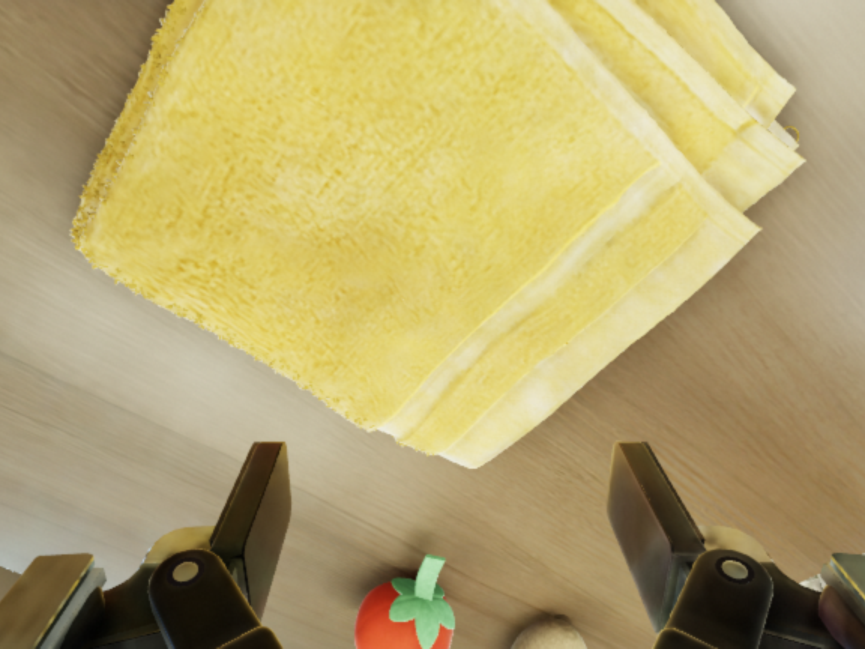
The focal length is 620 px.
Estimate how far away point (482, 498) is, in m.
0.307
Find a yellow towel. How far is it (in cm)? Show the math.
Position in the image: (491, 281)
Endpoints: (70, 234), (754, 234)
Size in pixels = 754 − 70 = 684 px
True size ≈ 21.7 cm
Distance from the camera = focal length × true size ÷ size in pixels = 620 × 21.7 ÷ 684 = 19.7 cm
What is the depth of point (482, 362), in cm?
22.7
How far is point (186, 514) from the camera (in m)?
0.315
